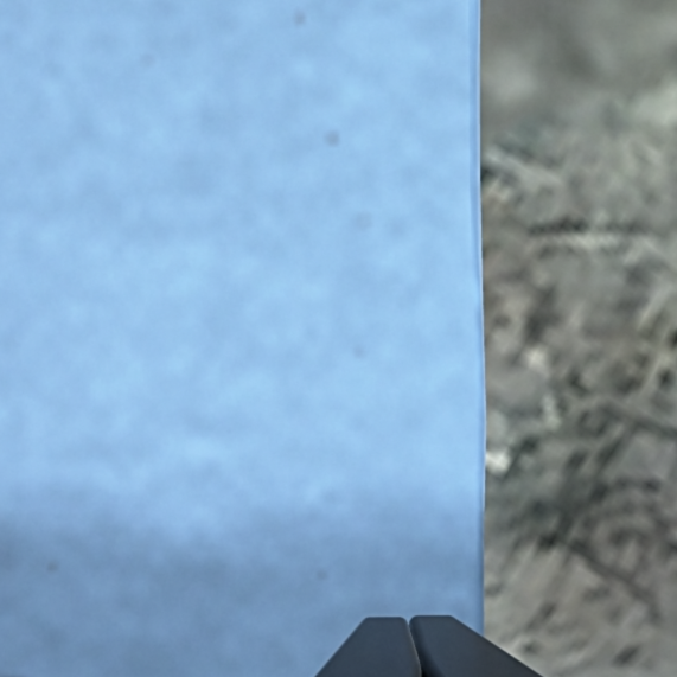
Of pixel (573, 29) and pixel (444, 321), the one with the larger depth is pixel (573, 29).
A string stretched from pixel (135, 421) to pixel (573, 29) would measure 10 in.
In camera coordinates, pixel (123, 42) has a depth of 6 in.
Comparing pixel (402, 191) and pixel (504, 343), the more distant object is pixel (504, 343).
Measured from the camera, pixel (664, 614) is 14 in away.
